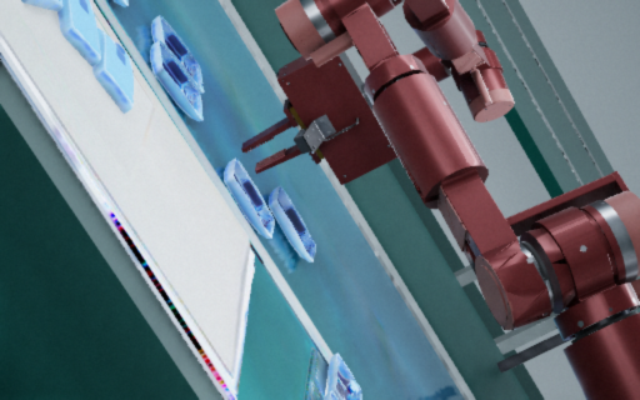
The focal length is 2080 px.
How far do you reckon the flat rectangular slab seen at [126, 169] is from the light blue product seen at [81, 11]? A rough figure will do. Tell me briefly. About 19 cm, straight-line.
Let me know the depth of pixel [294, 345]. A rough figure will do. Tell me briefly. The depth is 255 cm.
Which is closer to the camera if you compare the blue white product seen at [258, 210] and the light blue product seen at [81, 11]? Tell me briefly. The light blue product is the nearer one.
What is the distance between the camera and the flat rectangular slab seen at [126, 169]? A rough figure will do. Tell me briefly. About 222 cm from the camera.
